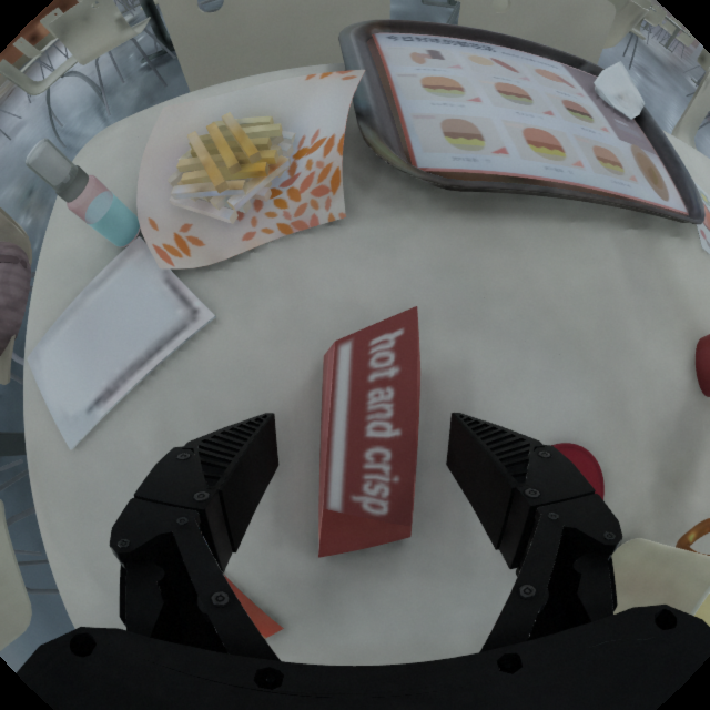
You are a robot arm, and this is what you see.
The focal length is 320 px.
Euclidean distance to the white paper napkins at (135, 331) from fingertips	6.5 in
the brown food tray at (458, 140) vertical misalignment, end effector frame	Up by 7.9 in
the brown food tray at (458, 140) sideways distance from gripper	Right by 3.1 in
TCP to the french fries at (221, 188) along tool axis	1.2 in
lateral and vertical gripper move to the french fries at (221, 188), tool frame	Left by 3.3 in and up by 5.4 in
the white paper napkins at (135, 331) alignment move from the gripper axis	Left by 6.1 in and up by 1.9 in
